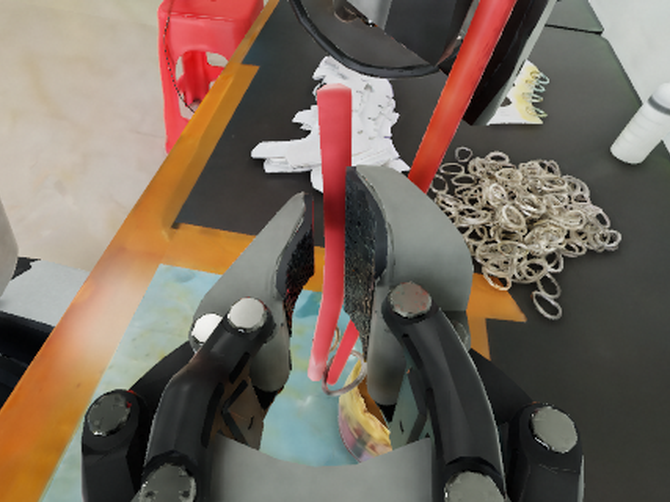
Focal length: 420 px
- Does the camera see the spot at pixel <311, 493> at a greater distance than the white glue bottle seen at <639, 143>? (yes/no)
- no
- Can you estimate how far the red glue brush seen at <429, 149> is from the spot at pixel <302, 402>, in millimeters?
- 250 mm
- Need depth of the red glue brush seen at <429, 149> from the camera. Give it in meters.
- 0.11 m
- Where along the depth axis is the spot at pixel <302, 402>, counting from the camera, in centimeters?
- 31 cm
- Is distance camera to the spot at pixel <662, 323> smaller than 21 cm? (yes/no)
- no
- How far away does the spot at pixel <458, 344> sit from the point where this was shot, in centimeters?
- 7 cm
